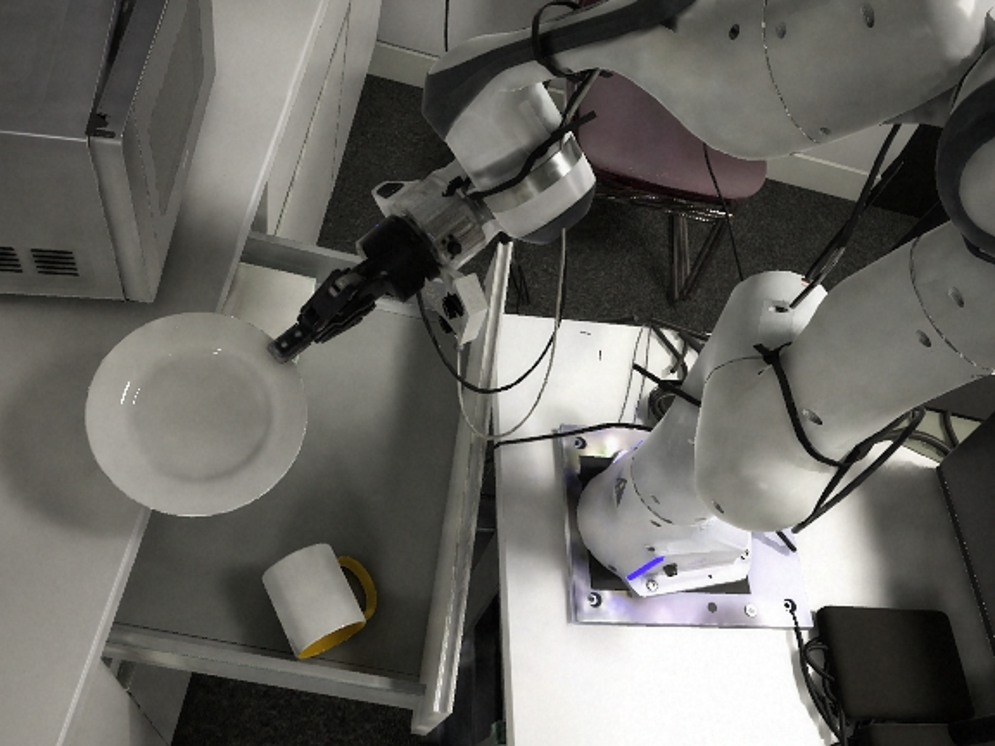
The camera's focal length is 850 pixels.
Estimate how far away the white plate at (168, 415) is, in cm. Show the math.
Real size ~ 18.8 cm
Edges: (84, 414), (307, 414)
Size in the image = 307 - 84 = 223 px
Distance = focal length * real size / size in the image = 850 * 18.8 / 223 = 71.7 cm
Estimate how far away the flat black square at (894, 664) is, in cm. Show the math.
Real size ~ 13.3 cm
Edges: (894, 607), (894, 721)
Size in the image = 721 - 607 = 114 px
Distance = focal length * real size / size in the image = 850 * 13.3 / 114 = 99.2 cm
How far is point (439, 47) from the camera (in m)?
2.347
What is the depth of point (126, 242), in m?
0.790
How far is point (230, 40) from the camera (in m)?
1.116
